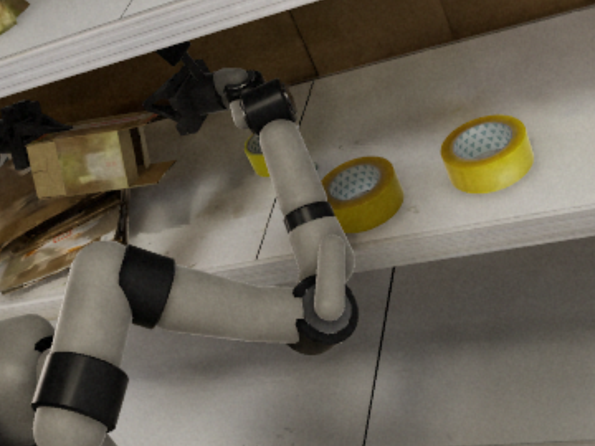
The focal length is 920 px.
Between pixel (x=511, y=132) and the flat carton at (x=65, y=253), the greater distance from the camera belongs to the flat carton at (x=65, y=253).
Between the brown cardboard box at (x=68, y=161) and pixel (x=349, y=311), the greater distance from the camera belongs to the brown cardboard box at (x=68, y=161).
Between pixel (x=397, y=10) and pixel (x=108, y=58), the greater distance from the camera belongs to pixel (x=397, y=10).
